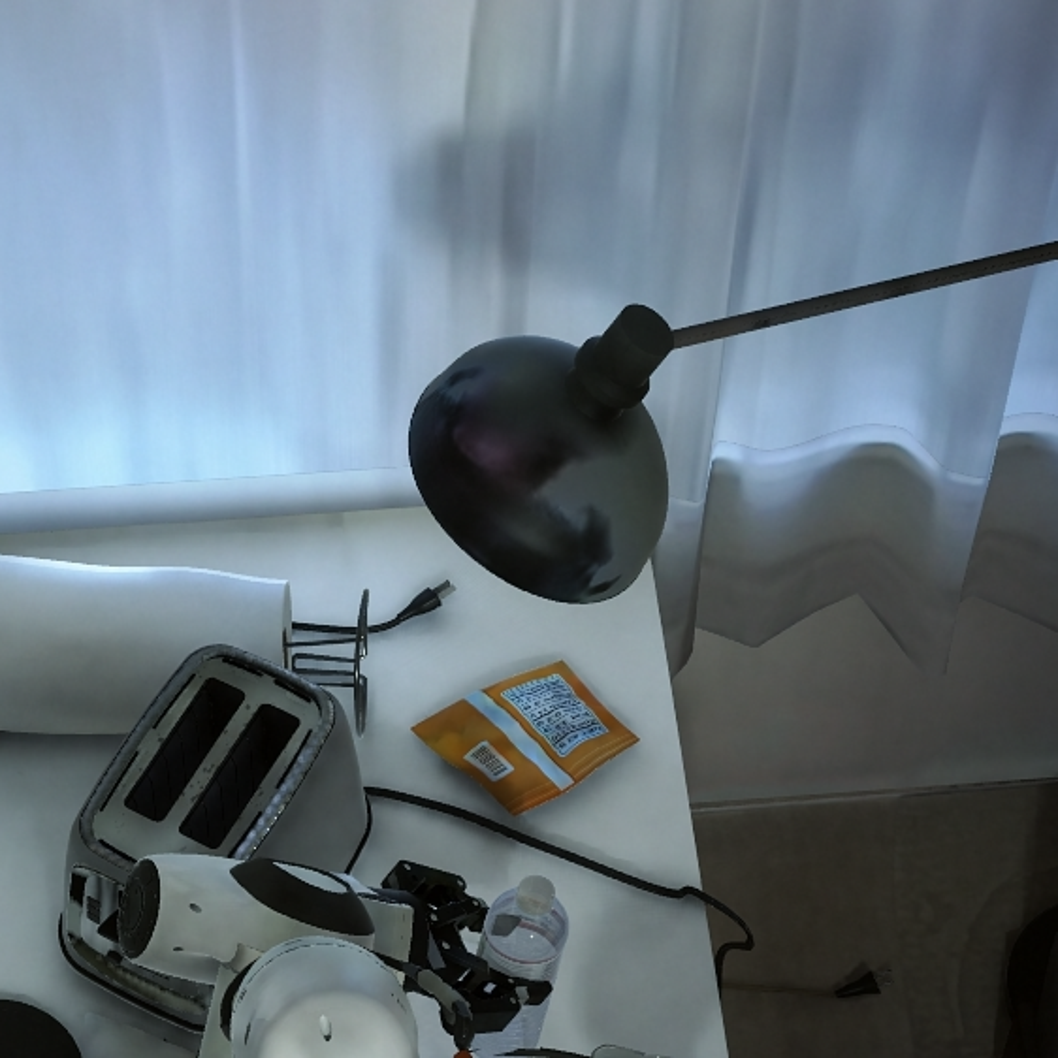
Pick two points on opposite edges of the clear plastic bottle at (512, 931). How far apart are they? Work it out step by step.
True size ≈ 5.9 cm
Endpoints: (484, 923), (564, 946)
Apparent size = sqrt((564 - 484)^2 + (946 - 923)^2) = 83 px
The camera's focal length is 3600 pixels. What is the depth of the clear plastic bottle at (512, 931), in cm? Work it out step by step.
Depth = focal length * true size / apparent size = 3600 * 5.9 / 83 = 255.9 cm
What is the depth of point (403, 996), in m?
2.114
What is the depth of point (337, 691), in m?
2.981
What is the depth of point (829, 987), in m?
3.620
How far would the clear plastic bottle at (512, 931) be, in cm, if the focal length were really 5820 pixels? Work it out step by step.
Depth = focal length * true size / apparent size = 5820 * 5.9 / 83 = 413.7 cm
